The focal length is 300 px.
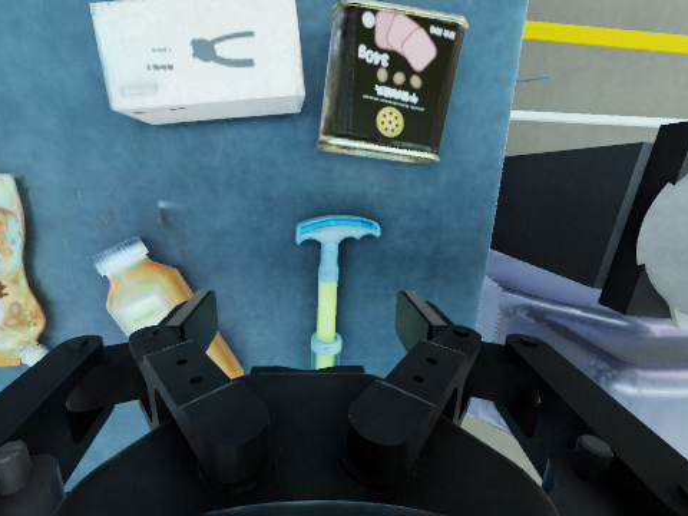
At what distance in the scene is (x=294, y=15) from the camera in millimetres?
190

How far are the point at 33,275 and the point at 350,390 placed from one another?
1.139ft

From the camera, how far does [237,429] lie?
50mm

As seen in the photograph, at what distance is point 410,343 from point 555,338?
14.95 inches

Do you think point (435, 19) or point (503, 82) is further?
point (503, 82)

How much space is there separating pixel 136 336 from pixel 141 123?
0.753ft

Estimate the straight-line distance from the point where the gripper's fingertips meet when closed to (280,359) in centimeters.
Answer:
18.8

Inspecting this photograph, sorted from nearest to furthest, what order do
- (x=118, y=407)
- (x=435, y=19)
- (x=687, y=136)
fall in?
(x=435, y=19)
(x=687, y=136)
(x=118, y=407)

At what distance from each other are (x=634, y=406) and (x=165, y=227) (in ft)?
1.623

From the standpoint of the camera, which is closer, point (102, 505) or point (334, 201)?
point (102, 505)

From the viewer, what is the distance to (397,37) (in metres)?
0.205

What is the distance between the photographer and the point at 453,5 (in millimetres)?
251

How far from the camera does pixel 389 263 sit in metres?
0.299

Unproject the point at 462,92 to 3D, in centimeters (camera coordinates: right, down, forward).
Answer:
(9.7, -13.9, 26.9)

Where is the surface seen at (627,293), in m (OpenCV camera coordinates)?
(0.260, 0.033, 0.315)

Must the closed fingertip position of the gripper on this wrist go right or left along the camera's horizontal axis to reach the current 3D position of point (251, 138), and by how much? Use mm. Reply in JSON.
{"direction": "left", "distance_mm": 62}

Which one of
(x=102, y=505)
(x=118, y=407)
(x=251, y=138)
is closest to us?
(x=102, y=505)

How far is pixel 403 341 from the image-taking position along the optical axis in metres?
0.138

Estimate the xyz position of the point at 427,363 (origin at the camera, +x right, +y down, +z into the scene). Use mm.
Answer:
(20, 26, 77)

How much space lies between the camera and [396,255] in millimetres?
298

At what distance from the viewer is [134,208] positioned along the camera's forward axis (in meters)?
0.255

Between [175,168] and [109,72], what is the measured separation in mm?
81

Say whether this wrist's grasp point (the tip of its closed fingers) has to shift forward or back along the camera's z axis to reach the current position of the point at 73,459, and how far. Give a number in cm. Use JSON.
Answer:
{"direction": "back", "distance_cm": 7.9}

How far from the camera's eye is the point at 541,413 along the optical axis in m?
0.084

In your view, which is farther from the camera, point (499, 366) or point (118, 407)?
point (118, 407)

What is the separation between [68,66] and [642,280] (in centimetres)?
52.6

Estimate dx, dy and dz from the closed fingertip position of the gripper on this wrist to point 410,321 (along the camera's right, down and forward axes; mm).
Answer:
(46, 3, -20)
